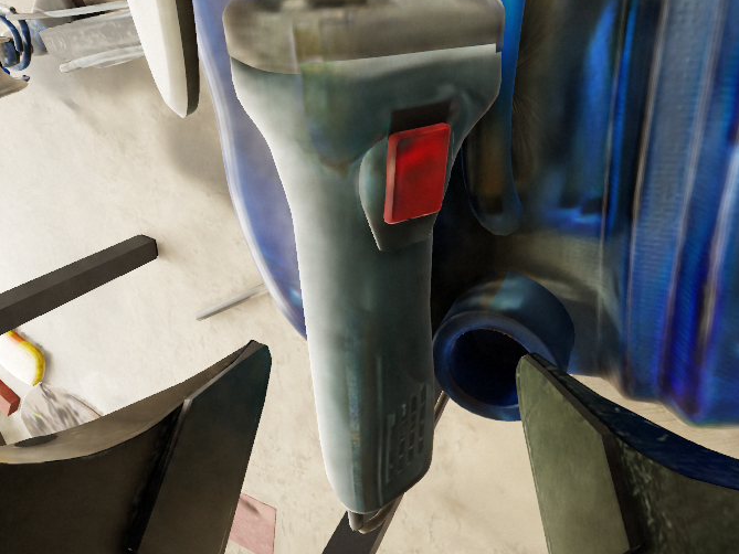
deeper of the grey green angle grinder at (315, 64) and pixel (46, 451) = the grey green angle grinder at (315, 64)
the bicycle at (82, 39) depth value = 68.9 cm
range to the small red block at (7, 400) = 164.6 cm
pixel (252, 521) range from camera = 132.8 cm
